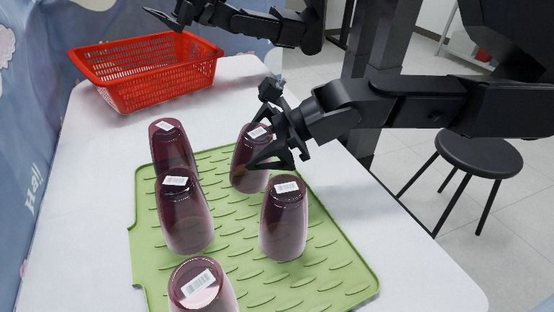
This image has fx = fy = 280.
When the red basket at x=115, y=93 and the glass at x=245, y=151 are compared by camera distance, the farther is the red basket.
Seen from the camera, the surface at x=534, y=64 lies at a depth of four hundred twenty-three millimetres.
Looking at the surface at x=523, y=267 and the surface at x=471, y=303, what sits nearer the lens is the surface at x=471, y=303.
